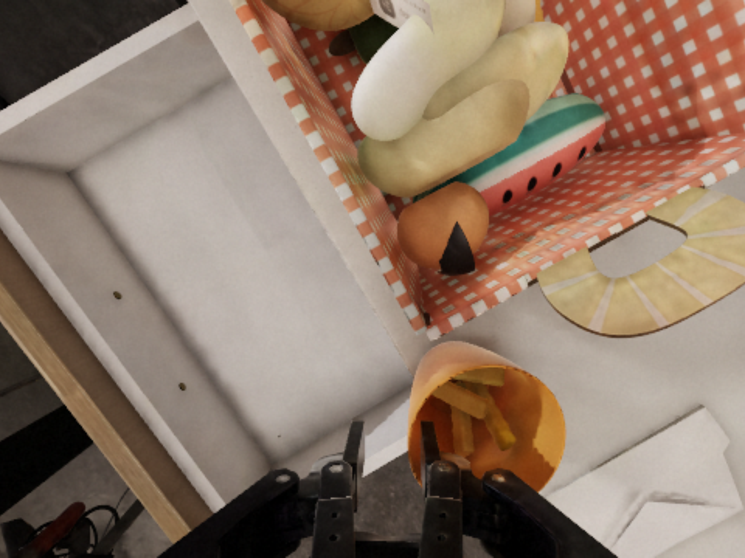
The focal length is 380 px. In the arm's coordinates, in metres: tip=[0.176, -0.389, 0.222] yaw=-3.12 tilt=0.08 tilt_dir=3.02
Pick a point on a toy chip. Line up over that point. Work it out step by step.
Toy chip: pixel (466, 397)
Where the gripper would land: (378, 327)
Gap right in the picture ≈ 0.046 m
Gap up in the picture ≈ 0.006 m (measured parallel to the ground, though from here the point appears below the landing spot)
Picture right, in the arm's axes = (cos(yaw), sin(yaw)) = (cos(-3.12), sin(-3.12)) = (-1.000, -0.022)
Picture up, in the arm's axes = (-sin(yaw), cos(yaw)) = (0.022, -1.000)
Move = gap right · picture right + gap up · picture up = 0.046 · (-1.000, -0.022) + 0.006 · (0.022, -1.000) = (-0.046, -0.007) m
Target = tip + move = (0.176, -0.389) + (-0.046, -0.007) = (0.130, -0.396) m
Distance to move = √((-0.046)² + (-0.007)²) = 0.047 m
Lined up already (within 0.02 m)? 0.047 ≥ 0.02, so no
